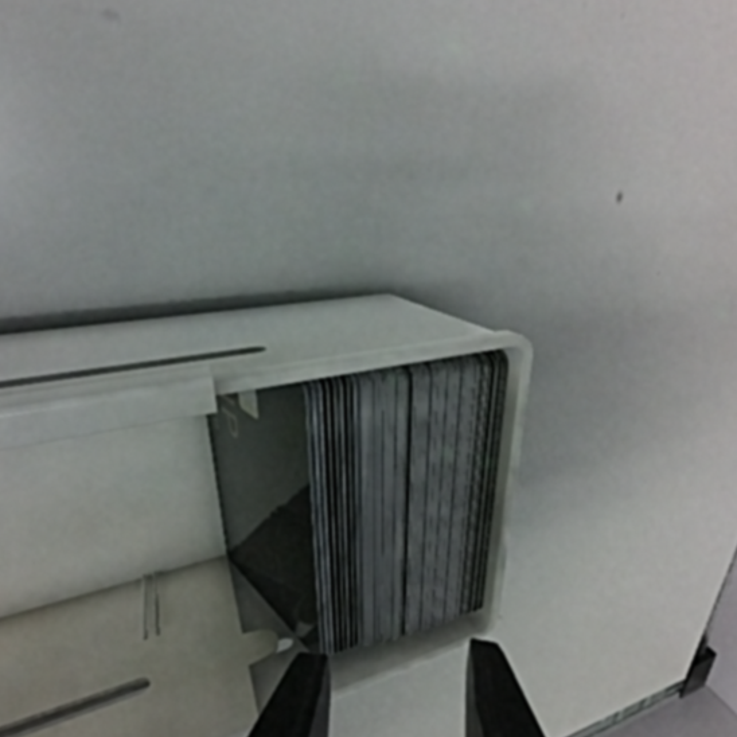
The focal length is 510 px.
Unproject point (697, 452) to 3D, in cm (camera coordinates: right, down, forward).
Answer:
(17.9, 4.6, 27.1)

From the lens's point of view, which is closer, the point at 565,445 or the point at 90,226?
the point at 90,226

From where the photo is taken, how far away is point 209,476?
6.42 inches

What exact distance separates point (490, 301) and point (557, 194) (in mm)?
44

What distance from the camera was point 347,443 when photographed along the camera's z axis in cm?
11.7

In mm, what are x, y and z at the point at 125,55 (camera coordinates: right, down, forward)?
(-56, -72, 119)

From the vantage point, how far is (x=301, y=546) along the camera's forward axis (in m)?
0.130

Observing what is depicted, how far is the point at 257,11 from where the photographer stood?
12.5 centimetres

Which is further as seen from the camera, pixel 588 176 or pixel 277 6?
pixel 588 176

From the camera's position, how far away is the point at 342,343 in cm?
11.6

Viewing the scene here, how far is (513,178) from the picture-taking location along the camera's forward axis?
167 mm

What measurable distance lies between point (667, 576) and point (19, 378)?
1.150ft

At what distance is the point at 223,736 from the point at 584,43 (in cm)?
22.1

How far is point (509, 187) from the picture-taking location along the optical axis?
0.168 metres

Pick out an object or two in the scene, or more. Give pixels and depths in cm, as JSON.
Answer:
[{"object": "grey plastic card", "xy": [320, 572], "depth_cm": 12.9}, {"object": "dark card", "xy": [273, 561], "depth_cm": 14.8}]

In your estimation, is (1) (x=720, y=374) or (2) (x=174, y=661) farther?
(1) (x=720, y=374)

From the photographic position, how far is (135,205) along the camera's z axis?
131 millimetres

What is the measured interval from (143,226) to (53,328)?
0.115ft
